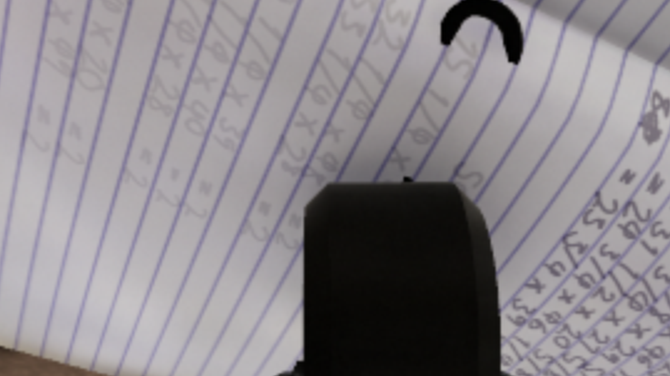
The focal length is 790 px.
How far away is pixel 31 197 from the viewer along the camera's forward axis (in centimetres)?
18.2

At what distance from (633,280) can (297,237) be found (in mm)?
78

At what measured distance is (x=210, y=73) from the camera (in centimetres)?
15.9

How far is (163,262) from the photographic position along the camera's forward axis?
0.19m

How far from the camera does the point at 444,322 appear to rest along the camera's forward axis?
0.14 metres

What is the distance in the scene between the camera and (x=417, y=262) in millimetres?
142

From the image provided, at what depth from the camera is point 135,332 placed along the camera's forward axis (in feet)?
0.70

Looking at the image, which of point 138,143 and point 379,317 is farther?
point 138,143

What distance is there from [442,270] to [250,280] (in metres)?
0.07

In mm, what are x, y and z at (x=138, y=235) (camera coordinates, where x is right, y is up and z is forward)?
(-47, -11, 187)

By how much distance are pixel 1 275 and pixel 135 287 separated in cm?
3.5

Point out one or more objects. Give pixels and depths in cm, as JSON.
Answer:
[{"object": "black yellow tape measure", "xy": [382, 342], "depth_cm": 13.7}]

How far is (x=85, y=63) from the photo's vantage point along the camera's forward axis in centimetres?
16.0

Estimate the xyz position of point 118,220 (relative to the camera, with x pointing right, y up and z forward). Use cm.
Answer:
(-5.1, -0.8, 18.5)

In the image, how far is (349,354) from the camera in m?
0.14

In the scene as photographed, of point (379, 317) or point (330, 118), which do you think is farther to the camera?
point (330, 118)

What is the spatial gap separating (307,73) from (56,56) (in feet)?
0.17
